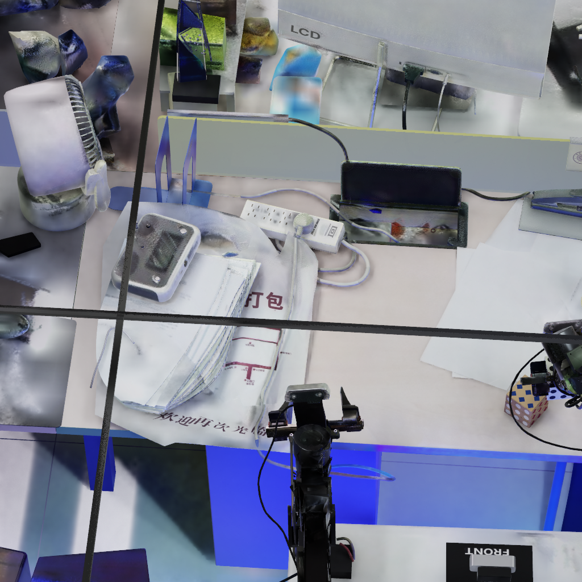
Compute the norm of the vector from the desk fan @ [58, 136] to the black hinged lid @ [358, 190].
Looks like 0.61 m.

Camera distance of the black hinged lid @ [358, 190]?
Approximately 4.51 m.

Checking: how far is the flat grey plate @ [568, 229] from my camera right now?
4.48 m or so.

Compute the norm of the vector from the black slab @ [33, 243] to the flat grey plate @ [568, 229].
approx 1.02 m

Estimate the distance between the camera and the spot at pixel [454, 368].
4.29 m or so.

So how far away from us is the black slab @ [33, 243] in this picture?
I'd estimate 4.45 m.

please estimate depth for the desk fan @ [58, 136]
4.26 m.

